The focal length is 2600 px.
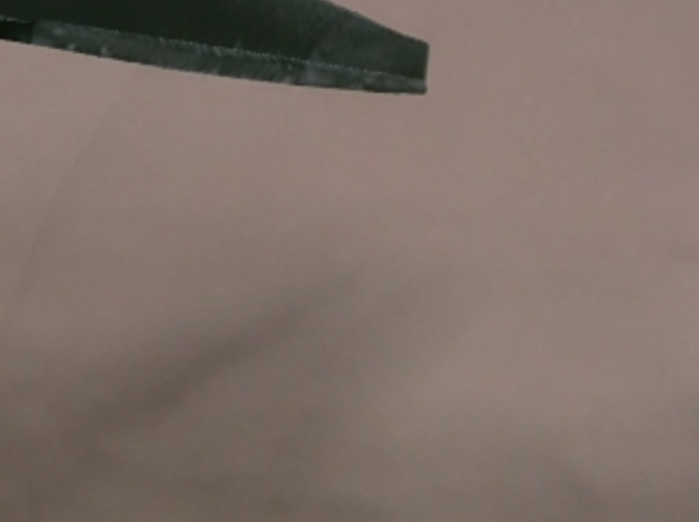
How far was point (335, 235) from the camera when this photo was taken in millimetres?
305

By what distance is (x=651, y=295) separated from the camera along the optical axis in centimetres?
28.2

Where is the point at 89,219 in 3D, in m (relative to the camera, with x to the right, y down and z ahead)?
(-0.032, -0.005, 0.318)

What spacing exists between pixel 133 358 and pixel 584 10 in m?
0.07

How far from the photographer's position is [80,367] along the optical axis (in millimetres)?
308

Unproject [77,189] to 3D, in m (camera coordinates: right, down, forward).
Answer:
(-0.034, -0.009, 0.321)

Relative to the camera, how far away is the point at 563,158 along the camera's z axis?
30.3 cm

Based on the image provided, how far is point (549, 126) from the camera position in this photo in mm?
309

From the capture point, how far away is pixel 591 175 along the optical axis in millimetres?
298

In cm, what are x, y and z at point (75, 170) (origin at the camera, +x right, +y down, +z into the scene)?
(-3.4, -1.1, 32.3)

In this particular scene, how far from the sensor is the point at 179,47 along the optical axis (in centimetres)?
22.8

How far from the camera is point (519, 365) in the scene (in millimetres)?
285

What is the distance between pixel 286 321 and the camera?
0.30 meters

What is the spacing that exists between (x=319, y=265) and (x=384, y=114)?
2.6 cm
